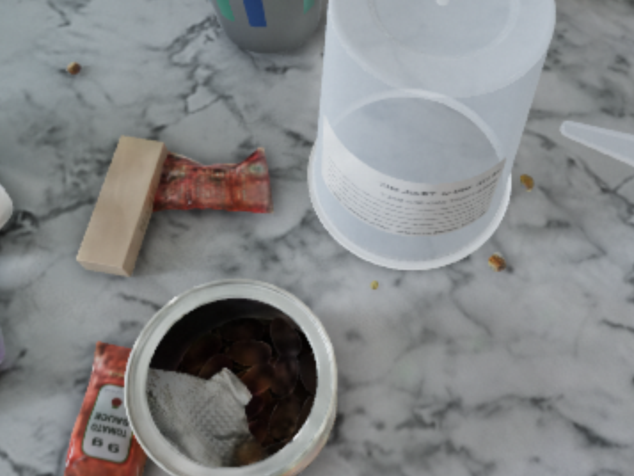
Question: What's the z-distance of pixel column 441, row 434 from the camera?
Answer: Its depth is about 0.310 m.

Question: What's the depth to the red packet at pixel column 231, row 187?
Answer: Looks like 0.358 m.

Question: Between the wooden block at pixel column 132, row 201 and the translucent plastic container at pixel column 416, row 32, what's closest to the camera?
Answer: That would be the translucent plastic container.

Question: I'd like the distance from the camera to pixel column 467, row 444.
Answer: The depth is 0.308 m.

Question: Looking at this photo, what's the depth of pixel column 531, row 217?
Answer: Roughly 0.353 m from the viewpoint.

